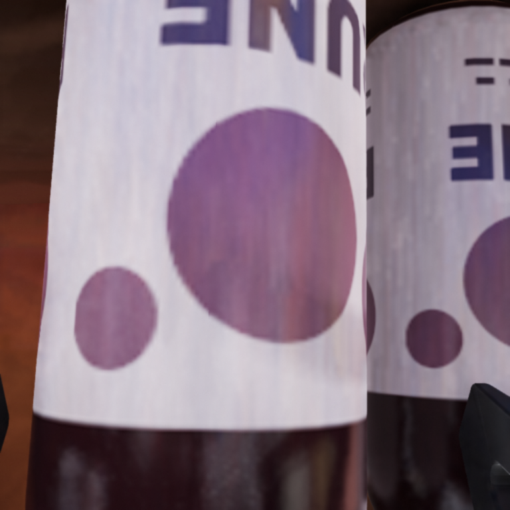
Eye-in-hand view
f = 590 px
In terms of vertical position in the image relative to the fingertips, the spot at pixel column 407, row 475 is further down.
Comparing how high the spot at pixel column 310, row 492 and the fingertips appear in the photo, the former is lower.
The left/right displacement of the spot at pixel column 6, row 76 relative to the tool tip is 4.0 inches left.
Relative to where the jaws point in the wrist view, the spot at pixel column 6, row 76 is 1.1 inches up.
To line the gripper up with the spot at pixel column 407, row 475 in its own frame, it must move 2.1 inches down.
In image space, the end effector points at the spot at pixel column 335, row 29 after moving up.
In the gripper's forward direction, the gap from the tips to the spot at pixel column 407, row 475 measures 1.2 inches.
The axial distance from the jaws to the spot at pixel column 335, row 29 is 1.1 inches.
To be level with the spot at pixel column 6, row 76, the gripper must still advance 6.5 inches.
